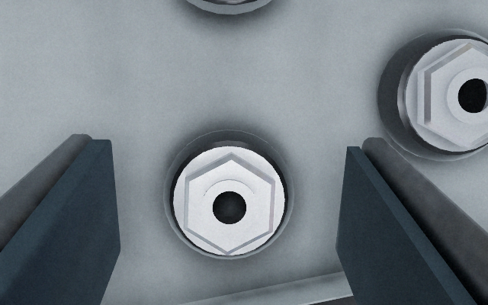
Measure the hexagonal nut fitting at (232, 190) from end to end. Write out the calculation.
Real span ≈ 2.9 cm
Opposite edges: (182, 240), (274, 149)
Apparent span = √((274 - 182)² + (240 - 149)²) = 129 px
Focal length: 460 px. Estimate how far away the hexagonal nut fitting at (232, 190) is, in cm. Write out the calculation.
Depth = focal length × real span / apparent span = 460 × 2.9 / 129 = 10.3 cm
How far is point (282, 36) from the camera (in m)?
0.10
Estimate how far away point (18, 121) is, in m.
0.10
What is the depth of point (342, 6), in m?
0.10
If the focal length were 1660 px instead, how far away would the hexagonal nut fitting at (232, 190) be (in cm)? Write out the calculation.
Depth = focal length × real span / apparent span = 1660 × 2.9 / 129 = 37.3 cm
